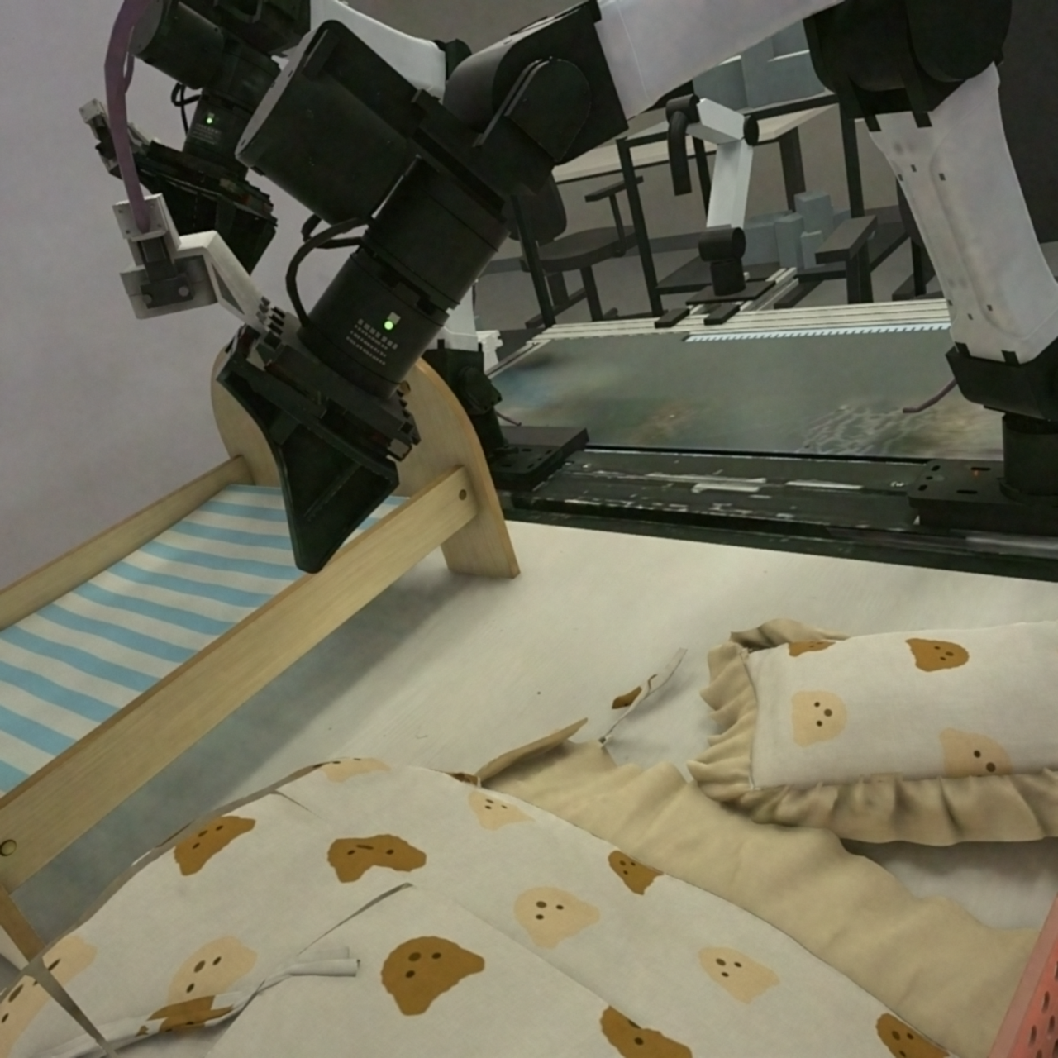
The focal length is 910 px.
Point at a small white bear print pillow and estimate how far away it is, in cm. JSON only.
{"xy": [893, 708], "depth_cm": 49.6}
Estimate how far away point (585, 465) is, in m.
1.048
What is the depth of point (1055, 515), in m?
0.691
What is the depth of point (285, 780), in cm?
50.5
